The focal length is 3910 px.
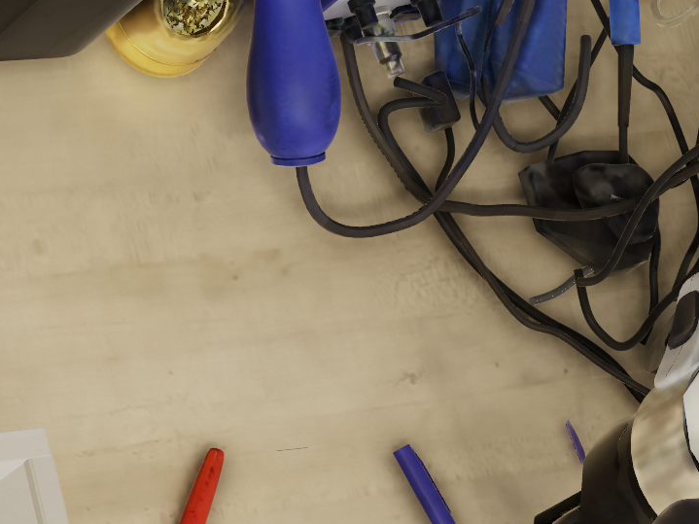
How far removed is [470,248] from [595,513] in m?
0.266

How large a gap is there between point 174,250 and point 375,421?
0.139 meters

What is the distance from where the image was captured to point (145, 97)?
80.59 inches

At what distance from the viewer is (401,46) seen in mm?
2137

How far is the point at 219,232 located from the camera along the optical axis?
6.695 feet

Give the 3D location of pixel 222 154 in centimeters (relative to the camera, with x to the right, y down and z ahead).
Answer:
(-6.7, -5.7, 205.8)

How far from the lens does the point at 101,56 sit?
2.043 m

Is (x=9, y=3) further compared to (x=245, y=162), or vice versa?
(x=245, y=162)

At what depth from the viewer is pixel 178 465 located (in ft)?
6.503

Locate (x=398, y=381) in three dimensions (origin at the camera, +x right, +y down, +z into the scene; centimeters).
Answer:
(2.6, 6.3, 206.3)

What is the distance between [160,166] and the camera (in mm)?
2037

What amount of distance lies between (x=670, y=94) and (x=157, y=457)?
415 mm

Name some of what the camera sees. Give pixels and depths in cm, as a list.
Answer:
- blue hot air gun handle (279, 109): 199.0 cm

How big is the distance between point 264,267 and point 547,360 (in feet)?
0.567

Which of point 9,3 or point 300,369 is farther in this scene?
point 300,369

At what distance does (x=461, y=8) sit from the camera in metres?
2.134

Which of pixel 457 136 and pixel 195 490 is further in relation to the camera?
pixel 457 136

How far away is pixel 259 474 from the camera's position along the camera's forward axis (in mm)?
2003
